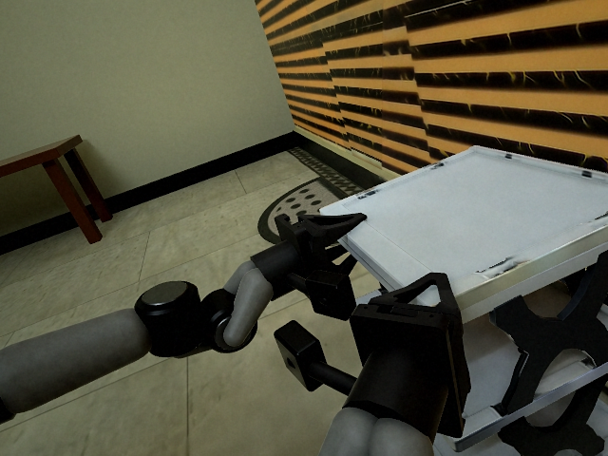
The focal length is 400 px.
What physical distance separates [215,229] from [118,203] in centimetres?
92.2

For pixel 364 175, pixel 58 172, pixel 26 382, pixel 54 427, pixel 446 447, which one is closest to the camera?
pixel 26 382

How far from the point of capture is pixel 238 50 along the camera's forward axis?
206.2cm

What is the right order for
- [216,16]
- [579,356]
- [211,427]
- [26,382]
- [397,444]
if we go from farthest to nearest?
[216,16] > [211,427] > [579,356] > [26,382] > [397,444]

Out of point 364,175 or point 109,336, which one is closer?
point 109,336

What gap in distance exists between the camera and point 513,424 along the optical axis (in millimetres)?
389

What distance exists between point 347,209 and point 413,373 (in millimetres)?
294

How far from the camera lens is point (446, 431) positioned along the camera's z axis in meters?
0.281

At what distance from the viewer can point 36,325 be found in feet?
4.069

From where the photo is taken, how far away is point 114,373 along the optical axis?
0.909m

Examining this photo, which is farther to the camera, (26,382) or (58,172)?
(58,172)

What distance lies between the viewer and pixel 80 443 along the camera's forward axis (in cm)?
75.1

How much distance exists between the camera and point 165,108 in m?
2.066

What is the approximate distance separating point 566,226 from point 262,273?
292 millimetres

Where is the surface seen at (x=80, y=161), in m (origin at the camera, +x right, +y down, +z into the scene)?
(-1.100, -0.329, 1.942)

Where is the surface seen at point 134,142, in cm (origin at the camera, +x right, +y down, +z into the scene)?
(-89.4, -45.3, 208.2)

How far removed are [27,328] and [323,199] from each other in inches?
41.48

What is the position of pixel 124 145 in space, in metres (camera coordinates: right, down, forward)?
(-0.941, -0.432, 2.076)

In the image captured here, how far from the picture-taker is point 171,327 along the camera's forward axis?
0.387 meters

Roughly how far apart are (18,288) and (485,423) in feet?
5.815

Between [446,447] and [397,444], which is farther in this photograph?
[446,447]

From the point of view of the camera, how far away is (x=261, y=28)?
6.737 ft

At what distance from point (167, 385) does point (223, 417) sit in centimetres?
18.3
